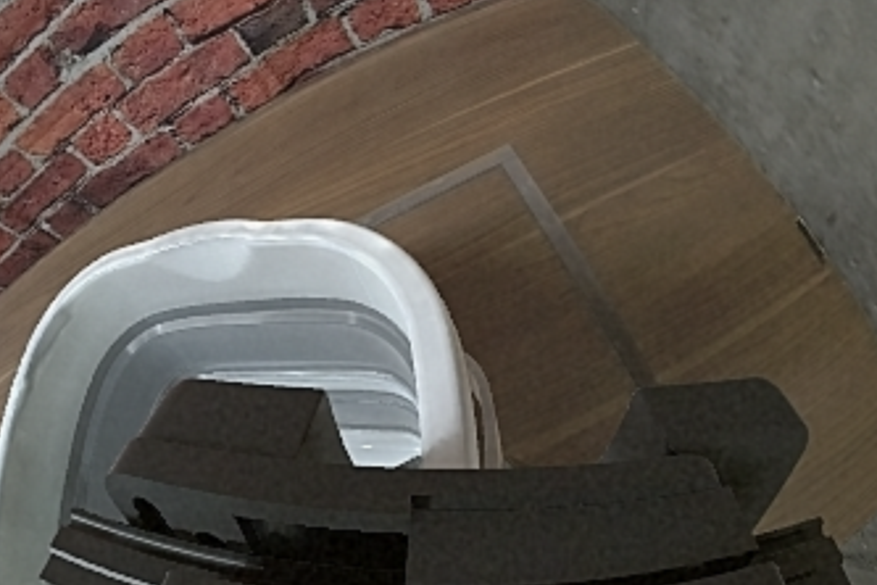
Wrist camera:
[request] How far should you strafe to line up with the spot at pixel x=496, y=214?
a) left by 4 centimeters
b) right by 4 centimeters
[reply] b) right by 4 centimeters
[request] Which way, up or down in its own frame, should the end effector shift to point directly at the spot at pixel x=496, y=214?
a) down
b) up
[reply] a) down
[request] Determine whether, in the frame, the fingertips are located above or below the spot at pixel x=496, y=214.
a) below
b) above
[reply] a) below
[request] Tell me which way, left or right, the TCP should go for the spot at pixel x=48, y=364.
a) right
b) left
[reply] b) left
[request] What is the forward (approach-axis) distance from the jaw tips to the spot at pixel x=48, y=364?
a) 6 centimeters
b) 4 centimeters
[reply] b) 4 centimeters
